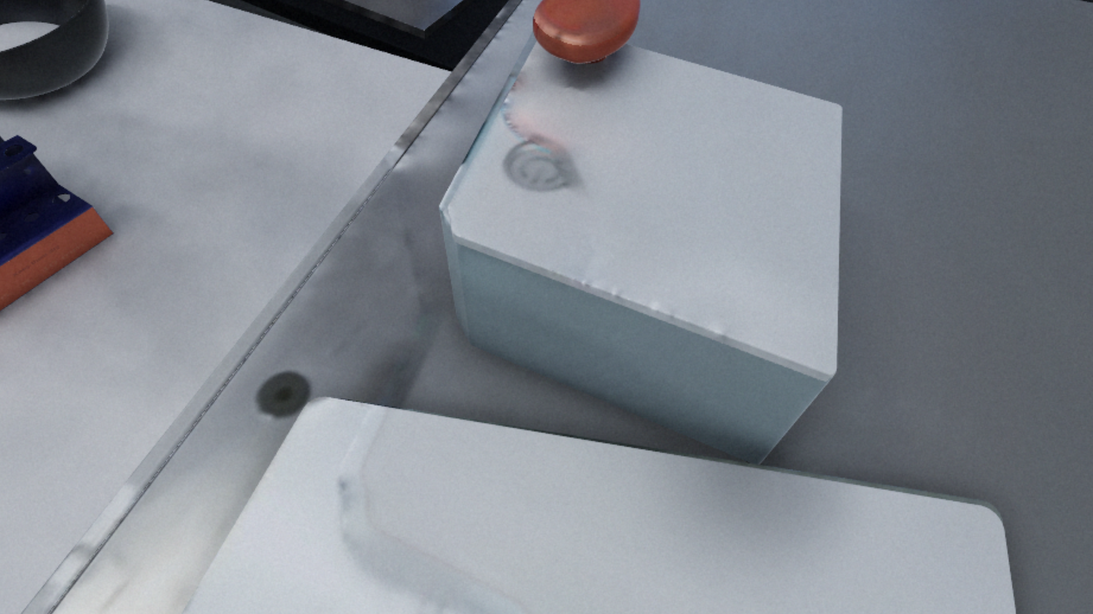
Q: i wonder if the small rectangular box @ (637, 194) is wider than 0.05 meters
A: Yes.
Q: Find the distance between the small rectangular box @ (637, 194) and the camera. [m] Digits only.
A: 0.18
